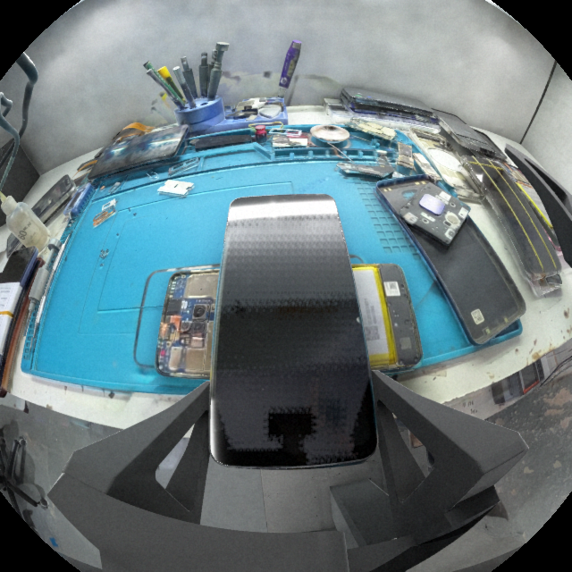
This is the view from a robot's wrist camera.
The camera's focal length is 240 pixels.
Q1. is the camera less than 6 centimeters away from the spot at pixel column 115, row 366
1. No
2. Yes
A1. 1

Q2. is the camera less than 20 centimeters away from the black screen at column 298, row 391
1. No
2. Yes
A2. 2

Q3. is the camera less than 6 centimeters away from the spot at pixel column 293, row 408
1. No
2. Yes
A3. 1

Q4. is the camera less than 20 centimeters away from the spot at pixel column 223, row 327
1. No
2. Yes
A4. 2

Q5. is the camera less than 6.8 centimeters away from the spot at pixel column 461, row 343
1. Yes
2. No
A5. 2

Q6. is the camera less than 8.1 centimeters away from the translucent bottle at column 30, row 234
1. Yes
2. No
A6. 2

